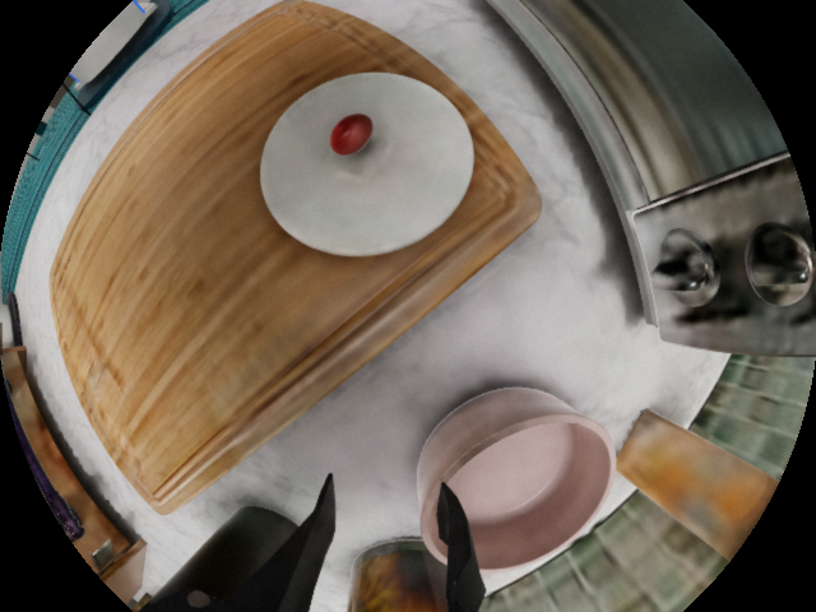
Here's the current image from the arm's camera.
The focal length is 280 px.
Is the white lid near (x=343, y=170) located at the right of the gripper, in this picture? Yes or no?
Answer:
no
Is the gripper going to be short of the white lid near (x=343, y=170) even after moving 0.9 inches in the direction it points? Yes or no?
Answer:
yes
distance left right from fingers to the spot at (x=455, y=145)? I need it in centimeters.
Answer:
right: 3.1 centimeters
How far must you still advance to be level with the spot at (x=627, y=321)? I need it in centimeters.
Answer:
8.1 centimeters
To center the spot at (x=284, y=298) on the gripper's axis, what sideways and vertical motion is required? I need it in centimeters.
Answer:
left: 5.6 centimeters, then up: 7.1 centimeters
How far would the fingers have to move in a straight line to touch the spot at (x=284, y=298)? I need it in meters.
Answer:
0.106 meters
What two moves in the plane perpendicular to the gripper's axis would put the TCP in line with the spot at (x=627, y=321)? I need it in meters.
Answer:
right: 0.165 meters, then up: 0.056 meters
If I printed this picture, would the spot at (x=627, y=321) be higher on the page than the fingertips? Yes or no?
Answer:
yes
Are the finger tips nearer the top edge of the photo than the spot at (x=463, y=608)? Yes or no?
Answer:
yes
